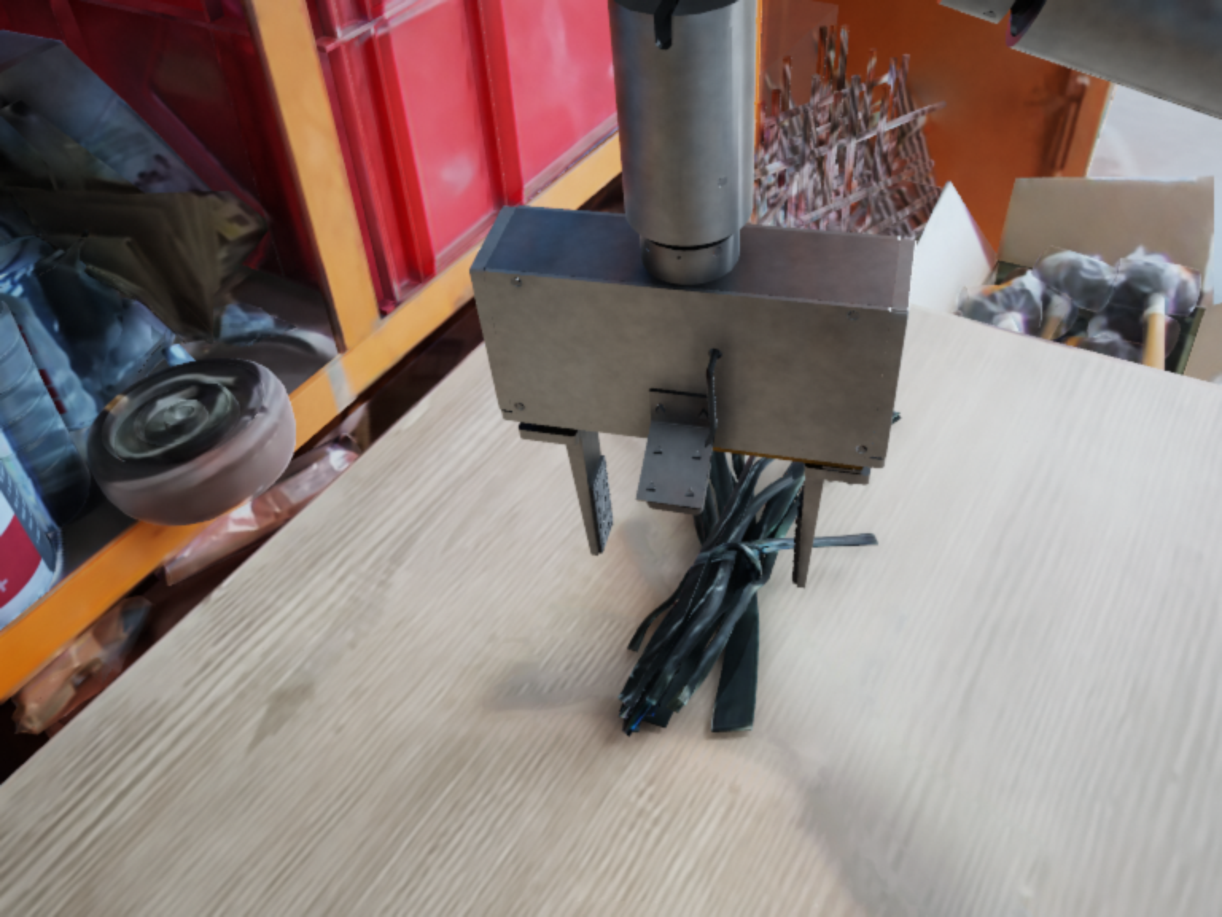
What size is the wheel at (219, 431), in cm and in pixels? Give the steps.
Actual size ≈ 11.5 cm
Edge pixels: (95, 481), (290, 403)
Apparent size = sqrt((290 - 95)^2 + (481 - 403)^2) = 210 px
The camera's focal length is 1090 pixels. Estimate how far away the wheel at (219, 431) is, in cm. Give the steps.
Depth = focal length * actual size / apparent size = 1090 * 11.5 / 210 = 59.7 cm
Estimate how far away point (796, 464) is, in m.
0.648
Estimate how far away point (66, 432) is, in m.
0.632
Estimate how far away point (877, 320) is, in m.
0.388
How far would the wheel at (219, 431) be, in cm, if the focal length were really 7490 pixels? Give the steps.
Depth = focal length * actual size / apparent size = 7490 * 11.5 / 210 = 410.2 cm
